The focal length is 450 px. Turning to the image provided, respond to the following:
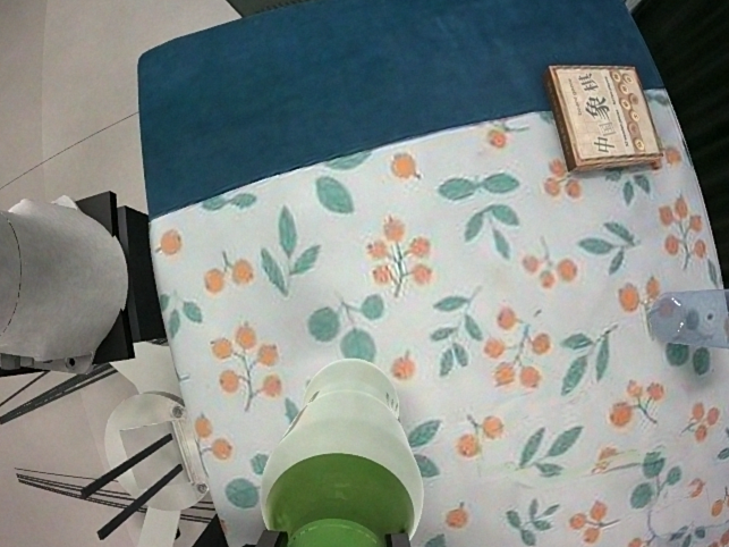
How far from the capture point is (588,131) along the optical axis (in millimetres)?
392

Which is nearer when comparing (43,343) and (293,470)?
(293,470)

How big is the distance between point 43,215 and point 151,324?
16.3cm

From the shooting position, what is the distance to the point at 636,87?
396 mm

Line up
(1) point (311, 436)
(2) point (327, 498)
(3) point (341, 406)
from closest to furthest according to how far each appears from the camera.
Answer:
1. (2) point (327, 498)
2. (1) point (311, 436)
3. (3) point (341, 406)

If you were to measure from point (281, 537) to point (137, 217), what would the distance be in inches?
16.57

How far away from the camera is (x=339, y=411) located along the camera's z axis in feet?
0.572

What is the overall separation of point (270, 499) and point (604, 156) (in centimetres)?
41.5

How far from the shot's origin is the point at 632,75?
397 mm

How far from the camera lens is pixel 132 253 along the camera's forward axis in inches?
16.54

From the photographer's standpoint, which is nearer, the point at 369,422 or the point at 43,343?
the point at 369,422

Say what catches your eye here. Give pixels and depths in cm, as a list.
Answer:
- brown box (595, 97): 39.5 cm

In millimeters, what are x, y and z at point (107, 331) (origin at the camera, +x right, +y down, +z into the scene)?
(-252, 56, 392)

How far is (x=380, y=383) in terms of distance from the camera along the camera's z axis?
0.883 ft

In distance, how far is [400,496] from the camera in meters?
0.136

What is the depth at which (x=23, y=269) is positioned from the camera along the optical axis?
0.266 metres

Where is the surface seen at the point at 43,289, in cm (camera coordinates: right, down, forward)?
(-25.0, 1.1, 29.1)

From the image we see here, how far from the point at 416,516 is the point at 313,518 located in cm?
4.3
